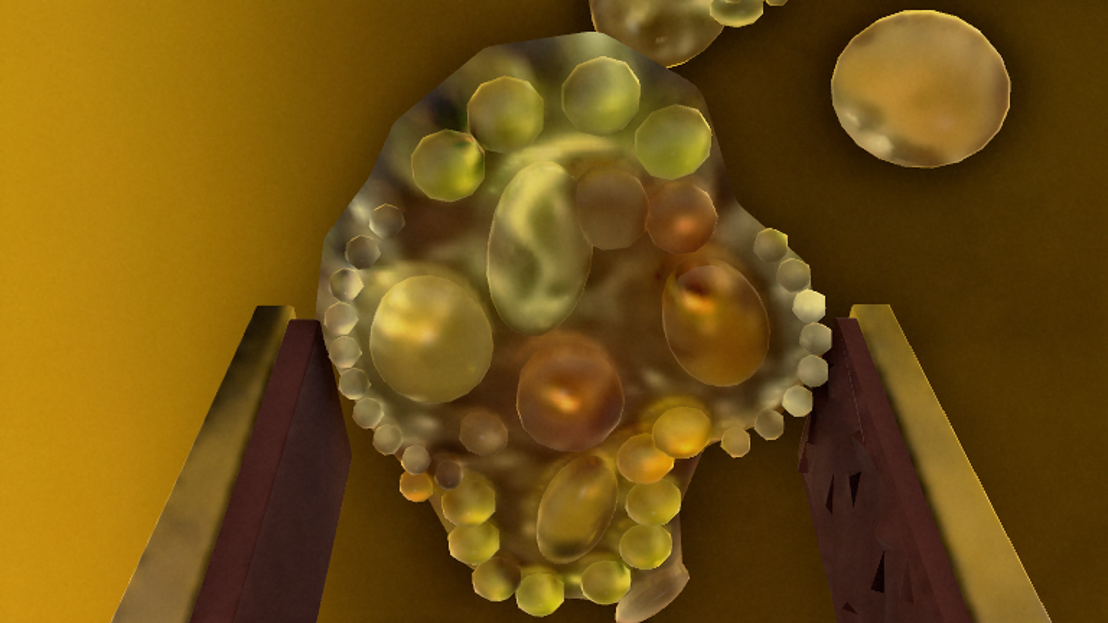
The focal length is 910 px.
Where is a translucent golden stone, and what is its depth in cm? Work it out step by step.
Location: (902, 107)
Opposite edges: (920, 10), (920, 166)
Span in the image = 166 − 10 = 156 px
Real span ≈ 1.7 cm
Depth = focal length × real span ÷ span in the image = 910 × 1.7 ÷ 156 = 9.9 cm
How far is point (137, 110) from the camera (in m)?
0.082
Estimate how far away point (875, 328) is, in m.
0.087
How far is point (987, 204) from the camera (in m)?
0.106
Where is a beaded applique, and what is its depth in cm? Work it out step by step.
Location: (629, 335)
Opposite edges: (381, 452), (749, 214)
Span in the image = √((749 − 381)² + (452 − 214)²) = 438 px
Real span ≈ 4.4 cm
Depth = focal length × real span ÷ span in the image = 910 × 4.4 ÷ 438 = 9.1 cm
